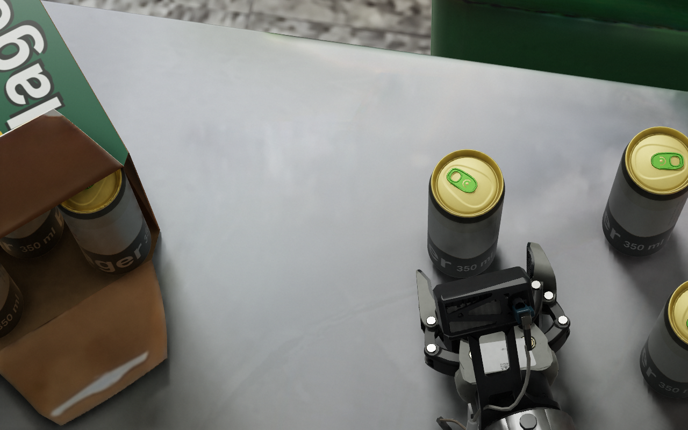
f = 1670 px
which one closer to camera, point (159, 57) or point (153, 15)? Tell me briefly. Looks like point (159, 57).
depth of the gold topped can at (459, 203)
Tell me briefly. Depth: 1.23 m.
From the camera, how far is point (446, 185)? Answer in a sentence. That's 1.24 m.
